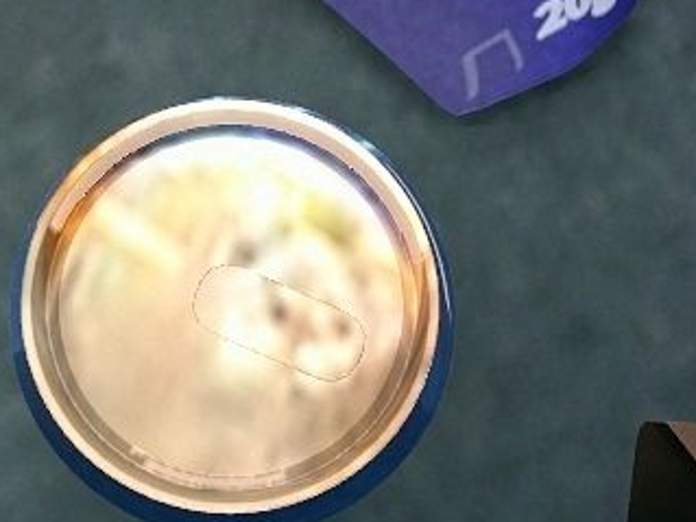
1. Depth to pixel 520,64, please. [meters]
About 0.290 m.
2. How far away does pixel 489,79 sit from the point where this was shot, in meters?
It's roughly 0.289 m from the lens.
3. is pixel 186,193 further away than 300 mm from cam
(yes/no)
no
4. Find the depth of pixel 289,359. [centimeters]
Roughly 18.1 cm.
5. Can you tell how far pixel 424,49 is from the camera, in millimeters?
Close to 290 mm.
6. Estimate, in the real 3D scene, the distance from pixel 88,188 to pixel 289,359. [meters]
0.036 m or so.
